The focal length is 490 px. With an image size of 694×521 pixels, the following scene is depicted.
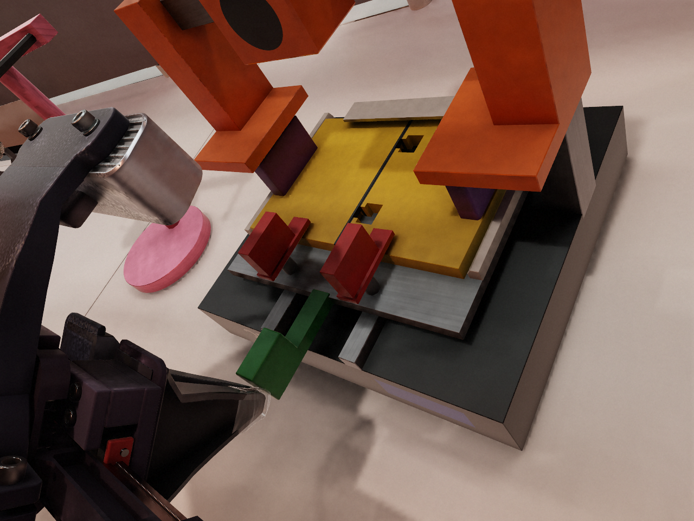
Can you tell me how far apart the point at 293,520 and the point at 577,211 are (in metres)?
0.191

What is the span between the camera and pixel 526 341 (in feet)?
0.632

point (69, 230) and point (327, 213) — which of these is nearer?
point (327, 213)

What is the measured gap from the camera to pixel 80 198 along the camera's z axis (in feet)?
0.493

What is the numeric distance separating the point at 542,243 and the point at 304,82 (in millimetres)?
349

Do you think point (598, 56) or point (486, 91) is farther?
point (598, 56)

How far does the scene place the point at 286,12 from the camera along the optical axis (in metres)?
0.165

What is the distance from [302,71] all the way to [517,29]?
39.3 centimetres

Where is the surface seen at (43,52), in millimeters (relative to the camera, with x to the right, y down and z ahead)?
(-474, -324, 770)

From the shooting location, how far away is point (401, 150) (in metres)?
0.276

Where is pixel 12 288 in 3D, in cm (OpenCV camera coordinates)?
(-8.2, 0.7, 12.0)

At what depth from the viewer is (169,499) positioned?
167 millimetres

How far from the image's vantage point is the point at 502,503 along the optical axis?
0.640 ft

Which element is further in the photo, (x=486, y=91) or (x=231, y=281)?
(x=231, y=281)

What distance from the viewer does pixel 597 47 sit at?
1.057 feet

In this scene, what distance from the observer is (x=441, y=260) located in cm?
20.7

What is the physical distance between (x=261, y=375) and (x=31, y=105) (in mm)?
261

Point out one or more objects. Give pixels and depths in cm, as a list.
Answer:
- earring stand (154, 261): 40.4 cm
- toy printer (533, 267): 21.0 cm
